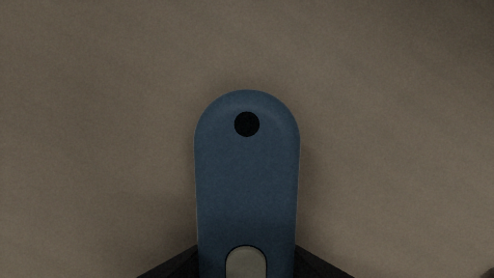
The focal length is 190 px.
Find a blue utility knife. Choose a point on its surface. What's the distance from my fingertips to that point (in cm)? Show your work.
Where the fingertips would meet: at (246, 262), depth ≈ 6.7 cm
Blue utility knife: at (238, 184), depth ≈ 5.1 cm
Forward = object depth - fingertip depth = 5.1 - 6.7 = -1.6 cm
Right of the fingertips ≈ -0.2 cm
Down from the fingertips ≈ -3.1 cm
Total distance = sqrt(forward^2 + right^2 + down^2) = sqrt((-1.6)^2 + (-0.2)^2 + (-3.1)^2) = 3.5 cm
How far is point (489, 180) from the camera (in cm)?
8.4
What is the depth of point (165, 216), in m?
0.087
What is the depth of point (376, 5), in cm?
7.2
